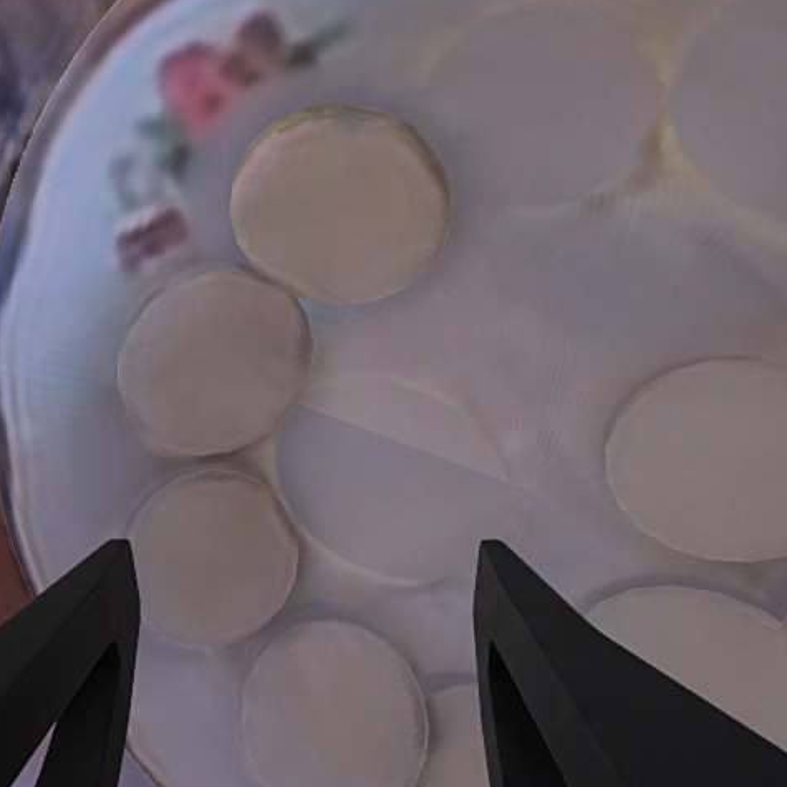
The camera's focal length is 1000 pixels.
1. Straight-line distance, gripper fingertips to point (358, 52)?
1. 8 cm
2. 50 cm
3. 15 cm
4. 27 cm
1
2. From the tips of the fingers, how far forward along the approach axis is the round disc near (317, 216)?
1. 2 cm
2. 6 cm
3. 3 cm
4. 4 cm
2
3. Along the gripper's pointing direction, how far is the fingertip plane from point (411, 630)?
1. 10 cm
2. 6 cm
2
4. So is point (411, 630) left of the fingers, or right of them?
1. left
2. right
2
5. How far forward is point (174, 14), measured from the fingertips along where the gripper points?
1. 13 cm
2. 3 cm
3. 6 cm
3
